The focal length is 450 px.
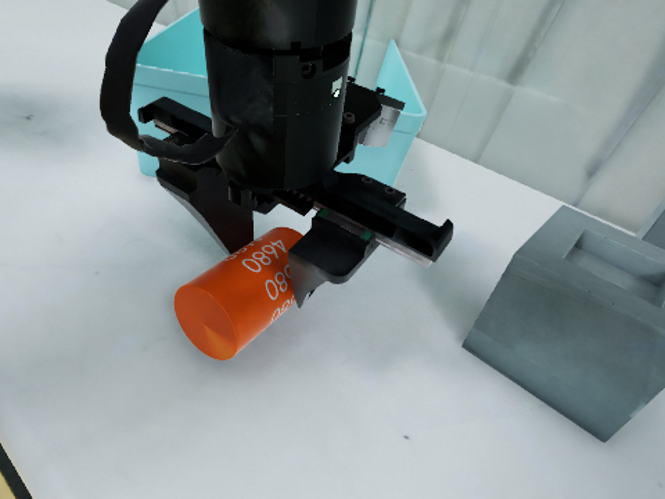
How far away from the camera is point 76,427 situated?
20.4 cm

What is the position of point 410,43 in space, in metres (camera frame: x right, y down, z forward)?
(0.094, -0.252, 0.559)

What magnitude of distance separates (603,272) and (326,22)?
0.235 meters

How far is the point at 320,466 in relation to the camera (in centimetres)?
21.8

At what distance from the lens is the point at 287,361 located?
26.4 centimetres

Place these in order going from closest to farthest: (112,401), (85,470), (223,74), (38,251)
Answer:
(223,74) → (85,470) → (112,401) → (38,251)

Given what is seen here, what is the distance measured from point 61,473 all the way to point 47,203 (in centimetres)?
22.6

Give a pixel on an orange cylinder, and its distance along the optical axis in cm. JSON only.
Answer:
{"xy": [237, 282], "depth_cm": 22.7}

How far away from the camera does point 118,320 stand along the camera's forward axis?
0.850 ft

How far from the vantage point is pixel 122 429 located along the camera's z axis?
0.209 meters

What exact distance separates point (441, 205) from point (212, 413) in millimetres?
314

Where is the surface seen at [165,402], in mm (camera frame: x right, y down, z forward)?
(-87, 80, 225)

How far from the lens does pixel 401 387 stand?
0.267 m

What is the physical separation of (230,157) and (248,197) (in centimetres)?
2.1

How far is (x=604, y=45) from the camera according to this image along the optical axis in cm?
45.0

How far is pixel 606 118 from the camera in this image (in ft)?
1.546

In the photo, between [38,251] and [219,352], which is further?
[38,251]

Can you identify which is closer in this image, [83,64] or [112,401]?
[112,401]
